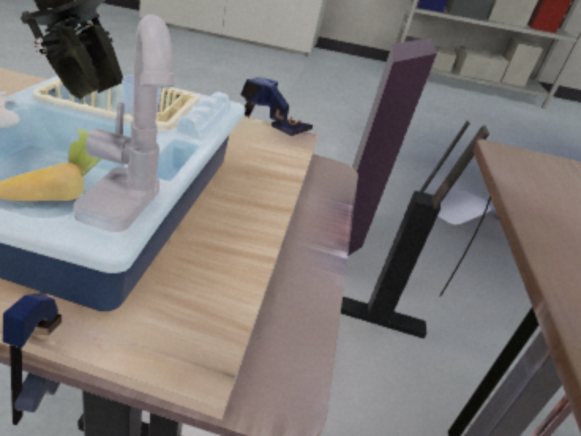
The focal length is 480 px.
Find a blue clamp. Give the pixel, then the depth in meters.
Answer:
(38,318), 0.346 meters

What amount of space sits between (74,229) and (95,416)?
0.936 ft

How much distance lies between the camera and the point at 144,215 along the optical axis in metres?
0.396

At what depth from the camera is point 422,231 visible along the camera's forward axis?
52.21 inches

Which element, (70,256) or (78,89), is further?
(78,89)

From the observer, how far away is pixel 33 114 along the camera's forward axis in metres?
0.544

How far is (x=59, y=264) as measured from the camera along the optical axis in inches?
14.76

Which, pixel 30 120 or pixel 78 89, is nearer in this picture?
pixel 78 89

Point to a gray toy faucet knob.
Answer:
(109, 149)

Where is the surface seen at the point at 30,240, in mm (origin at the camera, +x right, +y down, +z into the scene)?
(-200, 18, 342)

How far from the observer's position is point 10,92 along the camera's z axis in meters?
0.819

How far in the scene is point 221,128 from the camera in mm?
585

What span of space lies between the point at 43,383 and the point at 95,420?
0.639 ft

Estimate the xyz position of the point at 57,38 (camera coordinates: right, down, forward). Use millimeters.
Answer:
(-177, -137, 341)

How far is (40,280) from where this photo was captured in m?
0.391

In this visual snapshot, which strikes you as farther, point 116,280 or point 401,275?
point 401,275

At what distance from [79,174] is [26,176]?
5.4 cm

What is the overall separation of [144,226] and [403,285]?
1.143 metres

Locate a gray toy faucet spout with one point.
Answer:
(153,35)

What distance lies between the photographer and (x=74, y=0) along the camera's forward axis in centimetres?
34.2
